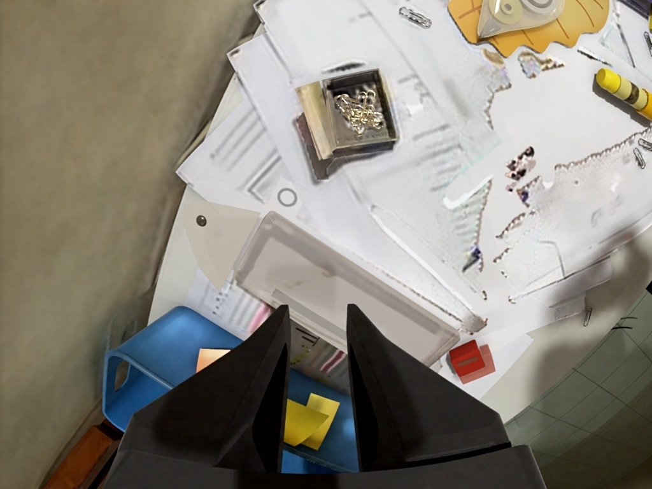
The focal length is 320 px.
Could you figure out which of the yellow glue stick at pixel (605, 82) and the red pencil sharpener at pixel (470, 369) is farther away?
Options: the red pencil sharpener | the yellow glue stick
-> the red pencil sharpener
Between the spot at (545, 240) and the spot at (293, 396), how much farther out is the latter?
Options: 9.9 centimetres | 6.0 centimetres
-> 6.0 centimetres
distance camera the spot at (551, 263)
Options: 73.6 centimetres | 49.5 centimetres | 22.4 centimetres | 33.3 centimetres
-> 22.4 centimetres
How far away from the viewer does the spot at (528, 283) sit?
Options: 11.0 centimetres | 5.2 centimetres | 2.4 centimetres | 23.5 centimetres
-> 23.5 centimetres
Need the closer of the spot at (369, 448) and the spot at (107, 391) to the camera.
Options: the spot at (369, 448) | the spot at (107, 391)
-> the spot at (369, 448)
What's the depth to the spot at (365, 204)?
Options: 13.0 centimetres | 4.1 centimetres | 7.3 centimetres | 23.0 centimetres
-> 23.0 centimetres
